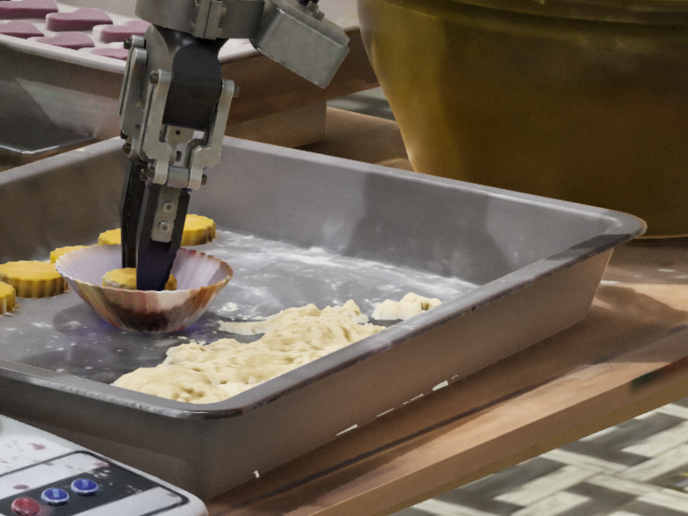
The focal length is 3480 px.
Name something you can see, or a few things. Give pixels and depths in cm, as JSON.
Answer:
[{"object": "cupcake liner", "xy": [80, 264], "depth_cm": 172.3}]

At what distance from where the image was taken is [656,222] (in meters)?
1.92

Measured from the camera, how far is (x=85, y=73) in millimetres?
1932

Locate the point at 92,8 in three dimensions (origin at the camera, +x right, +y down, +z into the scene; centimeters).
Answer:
(-16.1, -16.0, 223.1)

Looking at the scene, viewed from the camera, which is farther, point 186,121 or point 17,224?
point 17,224

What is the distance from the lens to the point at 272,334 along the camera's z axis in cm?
166.8

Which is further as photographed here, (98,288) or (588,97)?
(588,97)

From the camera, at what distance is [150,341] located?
1681 millimetres

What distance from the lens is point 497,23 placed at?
6.123 ft

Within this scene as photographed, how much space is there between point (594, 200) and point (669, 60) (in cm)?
9.8

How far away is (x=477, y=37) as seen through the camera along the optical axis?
1874 millimetres

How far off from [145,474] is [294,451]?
4.26 inches

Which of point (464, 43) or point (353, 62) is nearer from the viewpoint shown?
point (464, 43)

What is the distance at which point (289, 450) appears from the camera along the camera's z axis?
1.53 m

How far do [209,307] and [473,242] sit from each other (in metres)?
0.16

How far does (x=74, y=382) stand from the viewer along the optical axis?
1.46 metres

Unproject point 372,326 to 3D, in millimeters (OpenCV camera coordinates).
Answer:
(14, 33, 1689)

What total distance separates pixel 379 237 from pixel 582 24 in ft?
0.52
